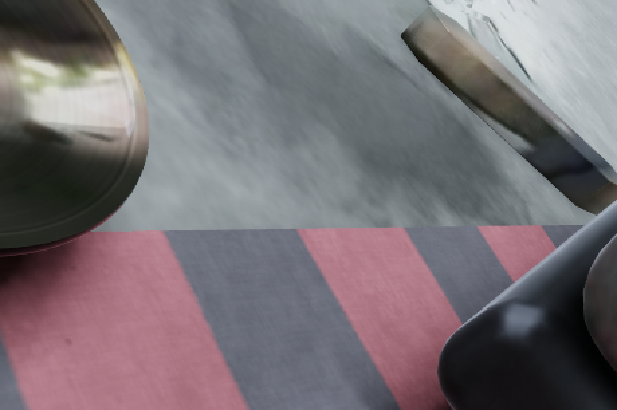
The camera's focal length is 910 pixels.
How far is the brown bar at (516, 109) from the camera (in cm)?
84.4
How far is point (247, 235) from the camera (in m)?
0.488
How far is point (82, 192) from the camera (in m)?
0.348
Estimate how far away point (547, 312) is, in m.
0.394
